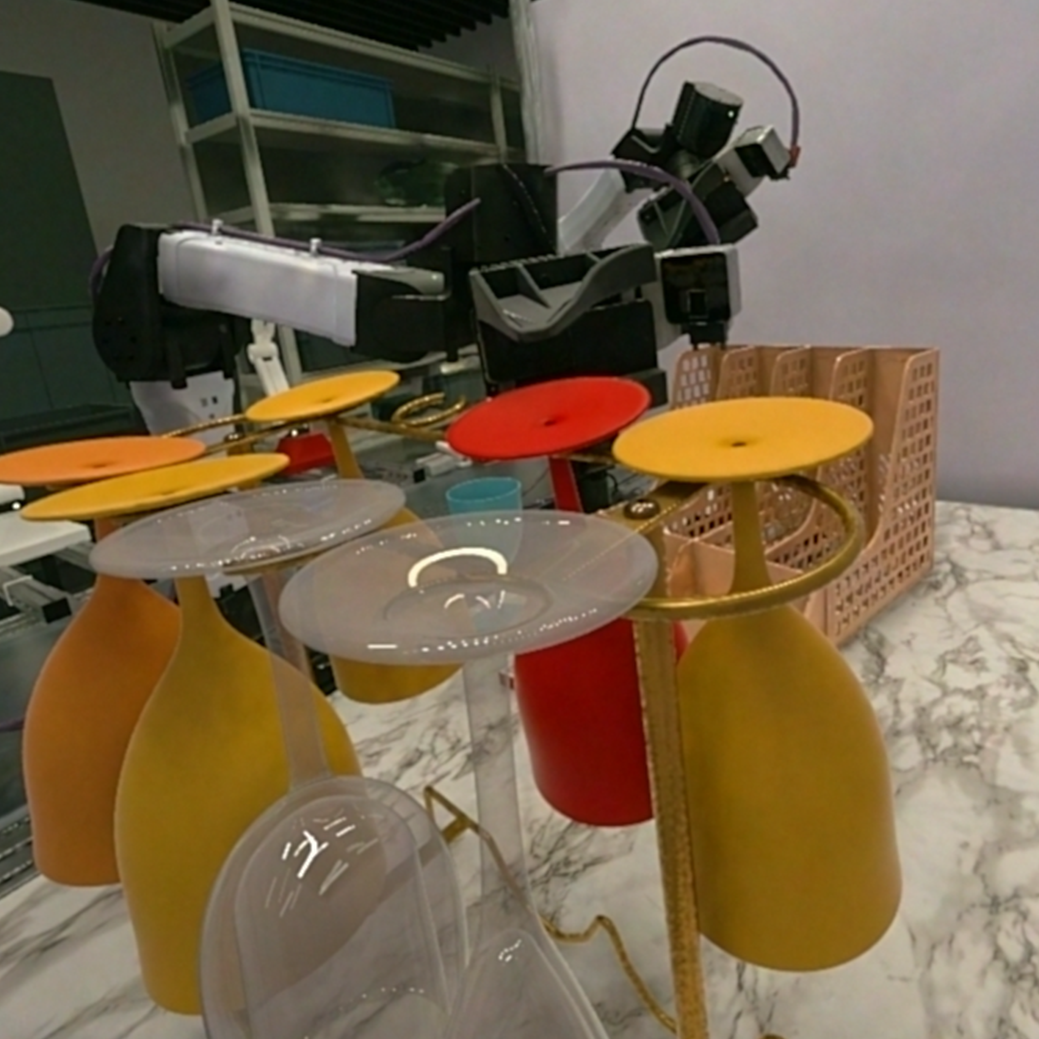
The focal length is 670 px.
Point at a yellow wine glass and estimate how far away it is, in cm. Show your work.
Pixel: (307, 406)
Edges: (246, 415), (399, 377)
Size in pixels = √((399 - 246)² + (415 - 377)²) = 158 px
Actual size ≈ 7.5 cm
Distance = focal length × actual size / size in pixels = 670 × 7.5 / 158 = 31.8 cm
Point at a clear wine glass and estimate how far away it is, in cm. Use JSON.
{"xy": [458, 610], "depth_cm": 11.3}
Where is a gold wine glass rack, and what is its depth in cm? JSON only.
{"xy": [680, 876], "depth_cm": 19.7}
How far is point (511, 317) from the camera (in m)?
0.298
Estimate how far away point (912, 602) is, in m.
0.764
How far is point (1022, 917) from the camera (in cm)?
40.1
